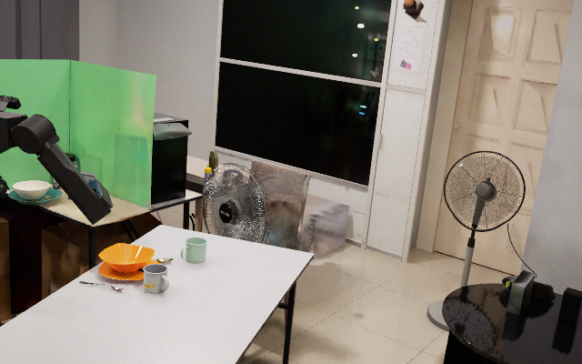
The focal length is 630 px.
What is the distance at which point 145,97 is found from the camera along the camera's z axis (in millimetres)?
3049

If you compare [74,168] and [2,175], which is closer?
[74,168]

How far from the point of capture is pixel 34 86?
10.609 feet

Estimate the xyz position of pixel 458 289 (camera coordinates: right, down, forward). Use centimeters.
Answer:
(86.4, 55.5, 326.1)

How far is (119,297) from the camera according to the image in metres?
2.21

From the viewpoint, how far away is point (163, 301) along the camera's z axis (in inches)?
87.01

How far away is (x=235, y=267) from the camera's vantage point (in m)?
2.55

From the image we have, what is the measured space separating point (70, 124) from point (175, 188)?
68.5 centimetres

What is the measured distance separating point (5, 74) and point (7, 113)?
30.71 inches

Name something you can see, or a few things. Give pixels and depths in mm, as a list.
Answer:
- electric fan (225,204): 3193 mm
- green mug (194,251): 2531 mm
- grey cup (153,279): 2237 mm
- orange bowl (140,255): 2480 mm

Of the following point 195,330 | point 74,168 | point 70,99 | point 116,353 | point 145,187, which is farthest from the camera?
point 70,99

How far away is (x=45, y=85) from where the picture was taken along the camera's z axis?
10.730 ft

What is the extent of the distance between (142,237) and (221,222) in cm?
55.2

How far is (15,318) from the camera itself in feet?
6.59

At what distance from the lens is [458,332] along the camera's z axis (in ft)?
9.23

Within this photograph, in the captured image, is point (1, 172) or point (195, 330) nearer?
point (195, 330)

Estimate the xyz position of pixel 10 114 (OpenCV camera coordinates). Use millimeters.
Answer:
(-1082, -261, 2444)

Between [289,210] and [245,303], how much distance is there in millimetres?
1208
